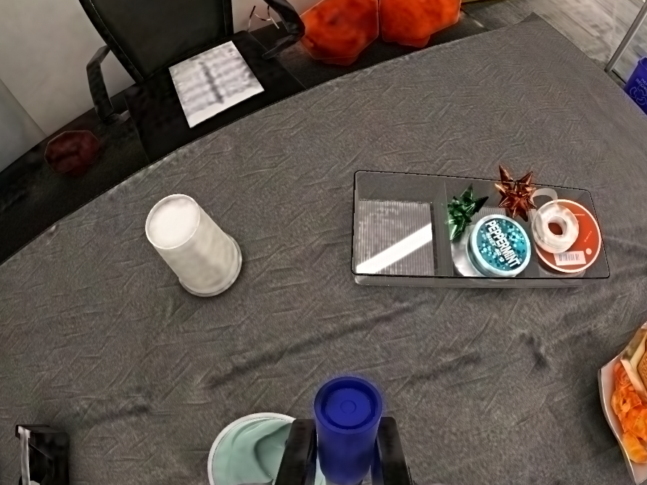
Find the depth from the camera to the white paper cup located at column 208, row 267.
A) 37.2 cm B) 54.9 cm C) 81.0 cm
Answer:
A
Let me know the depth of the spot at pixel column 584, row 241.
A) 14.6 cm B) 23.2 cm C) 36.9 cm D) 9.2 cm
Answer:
C
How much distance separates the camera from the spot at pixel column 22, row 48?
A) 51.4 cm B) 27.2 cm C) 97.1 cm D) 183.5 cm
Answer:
C
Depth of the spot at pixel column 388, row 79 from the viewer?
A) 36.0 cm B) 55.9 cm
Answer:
B
